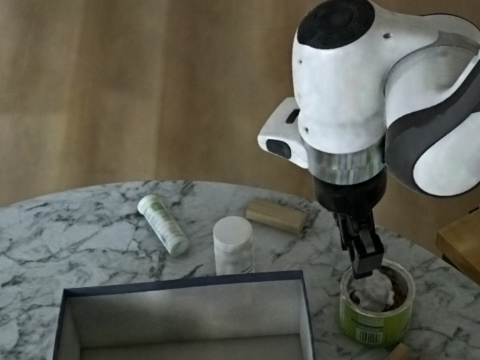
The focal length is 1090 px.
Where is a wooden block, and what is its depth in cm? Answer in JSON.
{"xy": [282, 222], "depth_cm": 137.8}
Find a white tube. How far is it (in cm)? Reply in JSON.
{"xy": [147, 208], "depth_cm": 140.0}
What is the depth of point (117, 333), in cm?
127.8
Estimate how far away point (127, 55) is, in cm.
280.1
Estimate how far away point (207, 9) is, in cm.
288.6
